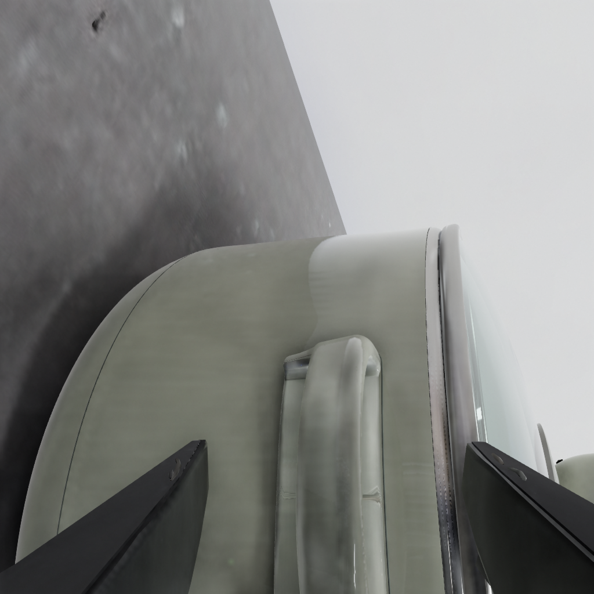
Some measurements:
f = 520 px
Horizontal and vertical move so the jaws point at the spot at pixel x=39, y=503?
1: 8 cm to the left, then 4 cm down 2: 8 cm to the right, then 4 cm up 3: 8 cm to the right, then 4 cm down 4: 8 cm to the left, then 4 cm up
1: 8 cm to the left, then 4 cm down
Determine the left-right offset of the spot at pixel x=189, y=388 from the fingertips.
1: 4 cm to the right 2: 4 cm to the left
2: 4 cm to the left
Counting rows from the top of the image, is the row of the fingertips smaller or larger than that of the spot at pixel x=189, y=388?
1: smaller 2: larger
2: larger
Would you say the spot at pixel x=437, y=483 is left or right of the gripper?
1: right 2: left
1: right
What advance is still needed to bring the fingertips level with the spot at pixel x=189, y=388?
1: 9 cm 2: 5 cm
2: 5 cm
